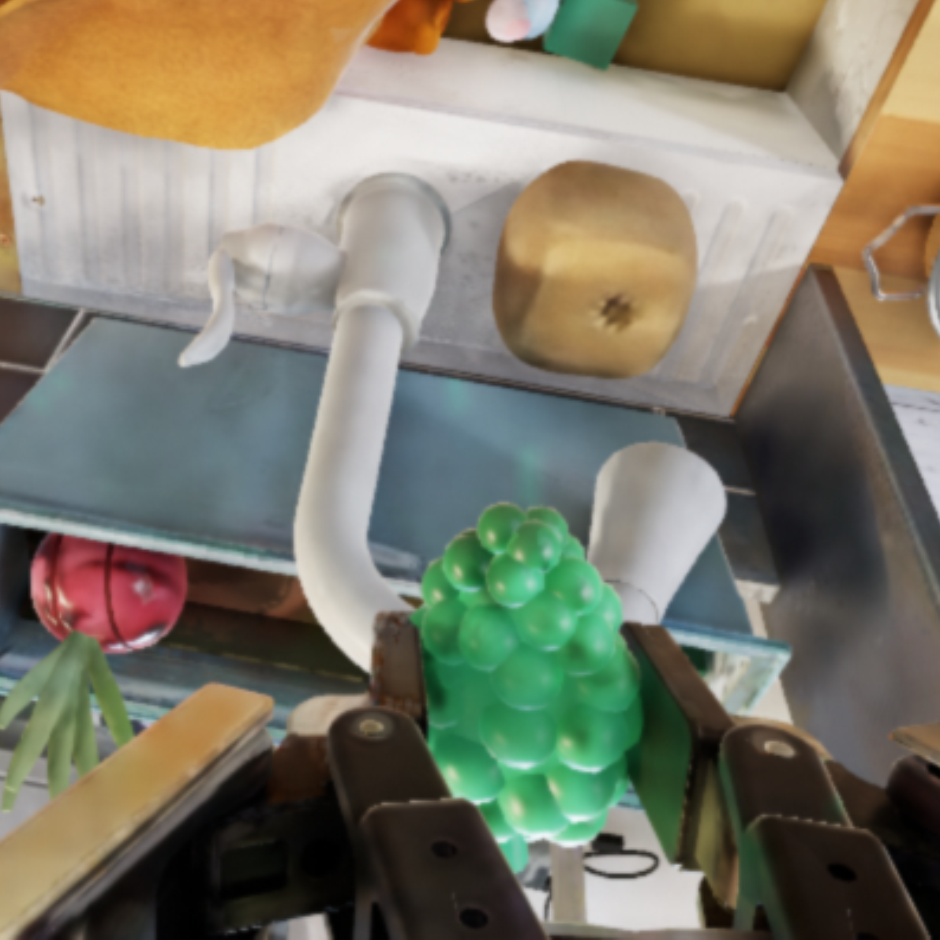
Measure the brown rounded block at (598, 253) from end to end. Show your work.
True size ≈ 7.7 cm
Opposite edges: (578, 376), (613, 166)
Apparent size = √((613 − 578)² + (376 − 166)²) = 213 px
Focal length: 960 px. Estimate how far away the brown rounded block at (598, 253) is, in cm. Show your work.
Distance = focal length × true size / apparent size = 960 × 7.7 / 213 = 34.7 cm
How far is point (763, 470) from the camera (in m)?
0.388
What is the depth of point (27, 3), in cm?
29.2
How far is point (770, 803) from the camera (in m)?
0.107
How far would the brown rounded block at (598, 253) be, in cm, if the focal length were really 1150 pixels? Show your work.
Distance = focal length × true size / apparent size = 1150 × 7.7 / 213 = 41.6 cm
